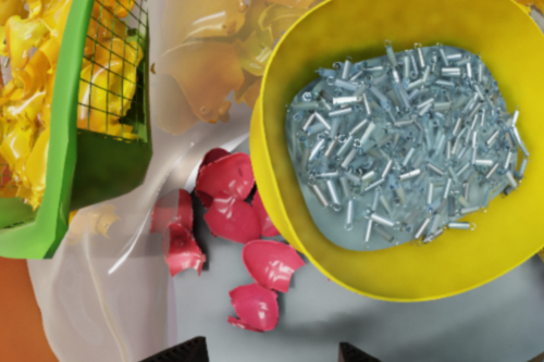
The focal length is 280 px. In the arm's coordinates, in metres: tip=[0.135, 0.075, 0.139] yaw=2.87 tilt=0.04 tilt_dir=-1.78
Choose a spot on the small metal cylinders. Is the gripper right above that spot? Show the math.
Small metal cylinders: pixel (386, 157)
Spot straight below the gripper: (282, 298)
Gap right in the picture ~ 0.071 m
Gap up in the picture ~ 0.112 m
Picture right, in the arm's axes = (cos(yaw), sin(yaw)) = (cos(2.87), sin(2.87)) = (-0.963, 0.268)
Picture up, in the arm's axes = (-sin(yaw), cos(yaw)) = (-0.268, -0.963)
Move = gap right * picture right + gap up * picture up = 0.071 * (-0.963, 0.268) + 0.112 * (-0.268, -0.963) = (-0.098, -0.089) m
Goal = tip + move = (0.135, 0.075) + (-0.098, -0.089) = (0.037, -0.014) m
Length of the move = sqrt((-0.098)**2 + (-0.089)**2) = 0.132 m
Lined up (within 0.02 m)? 0.132 >= 0.02, so no
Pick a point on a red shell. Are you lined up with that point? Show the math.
Red shell: pixel (261, 312)
Spot straight below the gripper: (282, 298)
Gap right in the picture ~ -0.017 m
Gap up in the picture ~ -0.013 m
Picture right, in the arm's axes = (cos(yaw), sin(yaw)) = (cos(2.87), sin(2.87)) = (-0.963, 0.268)
Picture up, in the arm's axes = (-sin(yaw), cos(yaw)) = (-0.268, -0.963)
Move = gap right * picture right + gap up * picture up = -0.017 * (-0.963, 0.268) + (-0.013) * (-0.268, -0.963) = (0.020, 0.008) m
Goal = tip + move = (0.135, 0.075) + (0.020, 0.008) = (0.155, 0.083) m
Length of the move = sqrt(0.020**2 + 0.008**2) = 0.022 m
Lined up (within 0.02 m)? 0.022 >= 0.02, so no
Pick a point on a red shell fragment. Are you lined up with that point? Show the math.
Red shell fragment: pixel (193, 254)
Spot straight below the gripper: (282, 298)
Gap right in the picture ~ -0.074 m
Gap up in the picture ~ 0.035 m
Picture right, in the arm's axes = (cos(yaw), sin(yaw)) = (cos(2.87), sin(2.87)) = (-0.963, 0.268)
Picture up, in the arm's axes = (-sin(yaw), cos(yaw)) = (-0.268, -0.963)
Move = gap right * picture right + gap up * picture up = -0.074 * (-0.963, 0.268) + 0.035 * (-0.268, -0.963) = (0.062, -0.054) m
Goal = tip + move = (0.135, 0.075) + (0.062, -0.054) = (0.197, 0.021) m
Length of the move = sqrt(0.062**2 + (-0.054)**2) = 0.082 m
Lined up (within 0.02 m)? 0.082 >= 0.02, so no
